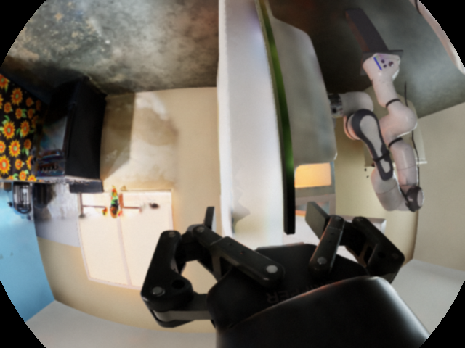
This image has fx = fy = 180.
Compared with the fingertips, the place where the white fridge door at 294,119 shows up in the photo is higher.
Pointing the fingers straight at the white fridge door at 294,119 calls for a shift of 0.051 meters right and 0.090 meters up.
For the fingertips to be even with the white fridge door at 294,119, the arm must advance 0.055 meters.
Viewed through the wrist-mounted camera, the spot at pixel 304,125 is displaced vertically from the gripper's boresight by 0.084 meters up.
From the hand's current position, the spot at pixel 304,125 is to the right.
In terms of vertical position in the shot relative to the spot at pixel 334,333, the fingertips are further up.
